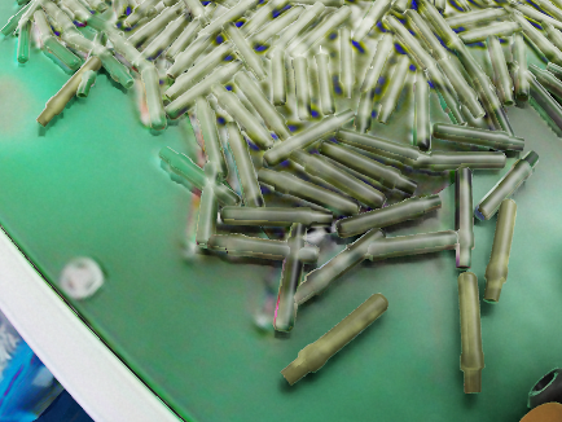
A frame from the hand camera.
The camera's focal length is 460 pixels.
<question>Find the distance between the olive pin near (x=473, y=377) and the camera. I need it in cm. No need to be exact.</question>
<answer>11</answer>
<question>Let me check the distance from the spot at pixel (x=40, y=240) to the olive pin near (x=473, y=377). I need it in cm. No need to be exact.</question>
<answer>14</answer>
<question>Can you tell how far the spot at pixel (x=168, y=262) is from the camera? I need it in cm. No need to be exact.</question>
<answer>13</answer>
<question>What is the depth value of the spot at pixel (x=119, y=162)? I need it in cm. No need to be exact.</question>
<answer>15</answer>
